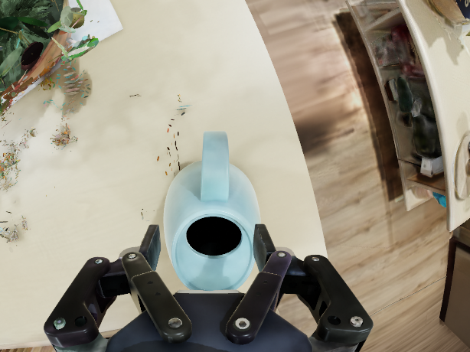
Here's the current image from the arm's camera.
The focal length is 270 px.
Lateral shift needed to align the end effector with the blue watering can located at (200, 227) in m? -> Close to 0.009 m left.
Does point (196, 39) appear on the right-hand side relative to the gripper? -> no
How far left or right should I steer the arm to line up with point (272, 171) in m? -> My estimate is 0.100 m right.
Looking at the gripper, is point (18, 63) off to its left or its right? -> Left, I think.
What up/down adjustment of the end effector, in its own frame, centers it on point (196, 39) in m? -> That's 0.181 m up, gripper frame.
